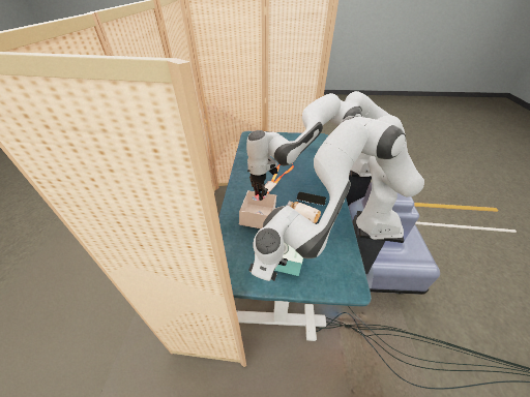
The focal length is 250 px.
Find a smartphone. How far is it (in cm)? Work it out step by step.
Location: (303, 197)
Edges: (297, 195), (325, 201)
Apparent size = sqrt((325 - 297)**2 + (201 - 195)**2) = 29 px
Actual size ~ 16.5 cm
Distance from the camera = focal length * actual size / apparent size = 250 * 16.5 / 29 = 142.2 cm
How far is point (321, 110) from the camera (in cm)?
106.7
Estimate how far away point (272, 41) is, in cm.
179.4
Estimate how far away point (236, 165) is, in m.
1.663
